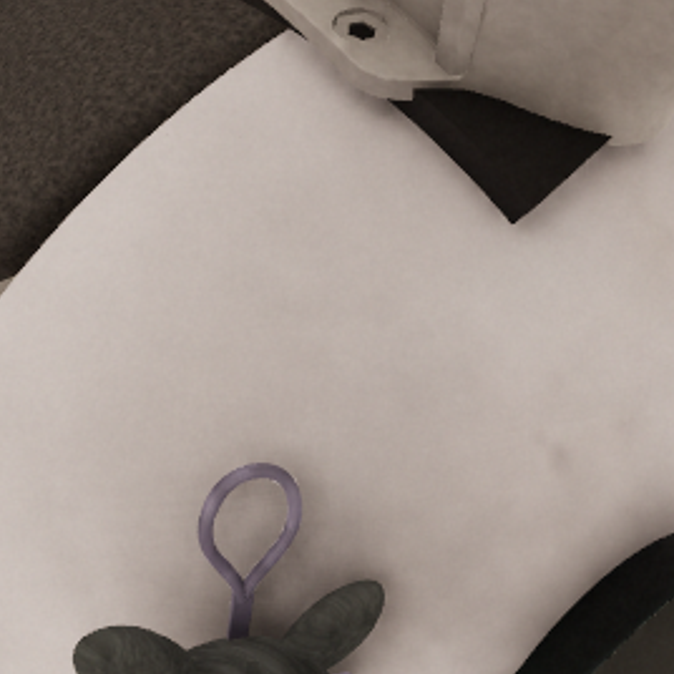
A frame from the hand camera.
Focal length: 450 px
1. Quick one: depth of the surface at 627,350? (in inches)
5.2
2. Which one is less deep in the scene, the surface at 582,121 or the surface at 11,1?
surface at 582,121
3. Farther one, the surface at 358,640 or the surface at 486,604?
surface at 486,604
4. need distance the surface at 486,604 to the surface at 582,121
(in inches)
6.1
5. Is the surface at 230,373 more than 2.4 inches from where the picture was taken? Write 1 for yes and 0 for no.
1
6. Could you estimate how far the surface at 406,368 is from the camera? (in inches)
5.0
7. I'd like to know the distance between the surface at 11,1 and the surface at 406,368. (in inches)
24.7
